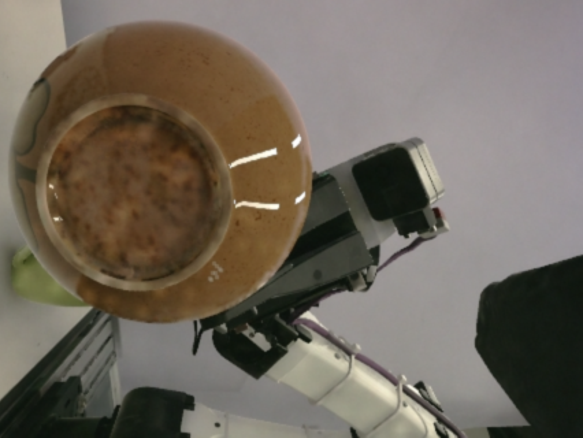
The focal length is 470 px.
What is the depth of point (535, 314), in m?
0.068
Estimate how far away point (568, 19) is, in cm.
66.6
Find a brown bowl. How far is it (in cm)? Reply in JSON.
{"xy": [140, 158], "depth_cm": 15.4}
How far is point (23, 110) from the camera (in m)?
0.170
